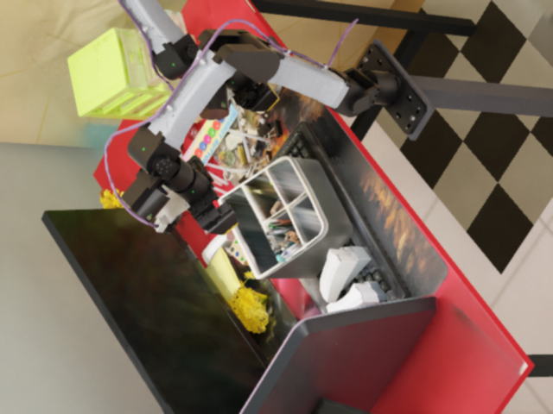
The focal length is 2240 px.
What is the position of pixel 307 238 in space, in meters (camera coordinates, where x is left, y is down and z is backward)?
(-0.058, 0.060, -4.270)

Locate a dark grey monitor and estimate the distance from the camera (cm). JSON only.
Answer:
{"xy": [295, 388], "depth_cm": 395.2}

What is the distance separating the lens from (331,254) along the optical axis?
4.240 meters

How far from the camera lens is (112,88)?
4.601 metres

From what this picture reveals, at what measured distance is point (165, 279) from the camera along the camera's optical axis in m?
4.448

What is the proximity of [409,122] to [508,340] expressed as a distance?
0.472 meters

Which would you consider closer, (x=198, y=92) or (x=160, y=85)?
(x=198, y=92)

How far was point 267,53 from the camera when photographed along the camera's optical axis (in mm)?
3964

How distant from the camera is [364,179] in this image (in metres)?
4.319

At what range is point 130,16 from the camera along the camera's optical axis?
4.246 metres

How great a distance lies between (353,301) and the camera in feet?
13.758

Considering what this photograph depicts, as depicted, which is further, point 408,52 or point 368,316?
point 408,52

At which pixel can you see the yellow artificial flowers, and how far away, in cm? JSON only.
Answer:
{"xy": [247, 305], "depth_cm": 448.5}

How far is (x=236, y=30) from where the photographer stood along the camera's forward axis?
13.154 ft

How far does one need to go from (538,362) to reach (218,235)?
2.613 feet

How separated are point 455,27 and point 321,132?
2.725 feet

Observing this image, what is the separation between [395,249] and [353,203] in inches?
5.41

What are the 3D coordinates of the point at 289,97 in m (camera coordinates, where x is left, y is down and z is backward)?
(-0.027, -0.221, -4.490)

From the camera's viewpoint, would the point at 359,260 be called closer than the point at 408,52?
Yes
